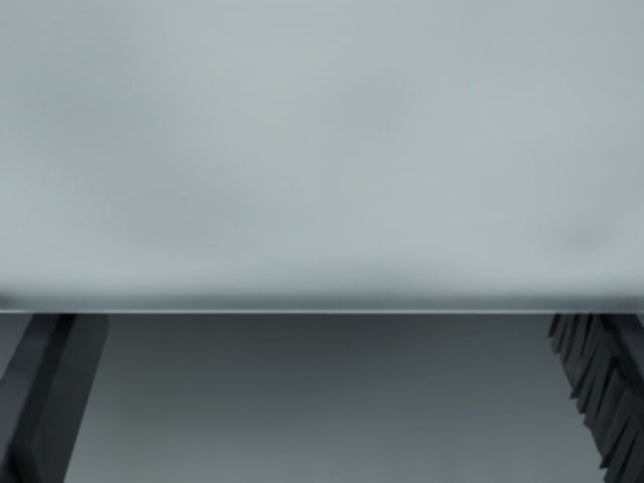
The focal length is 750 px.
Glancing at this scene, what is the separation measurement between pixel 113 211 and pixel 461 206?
50mm

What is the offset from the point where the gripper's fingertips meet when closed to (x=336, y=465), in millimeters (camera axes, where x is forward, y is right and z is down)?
(150, 4, 82)

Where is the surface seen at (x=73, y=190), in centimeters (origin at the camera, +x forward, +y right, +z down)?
(10.2, -3.4, -0.7)

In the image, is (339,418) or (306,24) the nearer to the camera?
(306,24)

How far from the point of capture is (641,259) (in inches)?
4.64

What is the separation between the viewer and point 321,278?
0.121 metres

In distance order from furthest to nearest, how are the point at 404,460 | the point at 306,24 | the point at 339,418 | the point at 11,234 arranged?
1. the point at 404,460
2. the point at 339,418
3. the point at 11,234
4. the point at 306,24

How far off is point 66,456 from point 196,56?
83mm

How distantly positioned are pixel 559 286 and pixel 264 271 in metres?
0.049

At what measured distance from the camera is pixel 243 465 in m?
0.308

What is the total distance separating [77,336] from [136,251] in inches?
1.35

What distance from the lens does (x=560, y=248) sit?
115mm

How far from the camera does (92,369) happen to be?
5.82 inches

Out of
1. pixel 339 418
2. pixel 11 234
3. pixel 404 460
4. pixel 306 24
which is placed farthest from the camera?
pixel 404 460

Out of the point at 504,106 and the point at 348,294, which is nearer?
the point at 504,106

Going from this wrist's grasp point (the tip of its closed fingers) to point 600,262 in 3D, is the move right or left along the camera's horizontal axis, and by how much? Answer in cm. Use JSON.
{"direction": "right", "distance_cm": 4.2}

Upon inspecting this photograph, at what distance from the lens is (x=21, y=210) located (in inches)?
4.14

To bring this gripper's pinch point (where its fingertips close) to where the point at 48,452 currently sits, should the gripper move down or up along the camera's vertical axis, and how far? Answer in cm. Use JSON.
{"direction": "down", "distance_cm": 2.4}

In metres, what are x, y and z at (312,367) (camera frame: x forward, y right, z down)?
(0.234, -0.003, 0.040)

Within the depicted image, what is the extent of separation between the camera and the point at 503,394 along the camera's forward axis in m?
0.252

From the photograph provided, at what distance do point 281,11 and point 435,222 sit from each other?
0.043 meters

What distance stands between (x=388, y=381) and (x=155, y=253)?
14.4 centimetres

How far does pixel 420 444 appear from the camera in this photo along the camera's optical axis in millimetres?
290

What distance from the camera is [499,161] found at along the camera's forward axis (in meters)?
0.098

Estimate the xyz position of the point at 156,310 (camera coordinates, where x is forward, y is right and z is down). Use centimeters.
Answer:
(12.9, -2.9, 1.2)

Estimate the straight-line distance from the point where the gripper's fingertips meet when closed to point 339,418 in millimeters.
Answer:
121
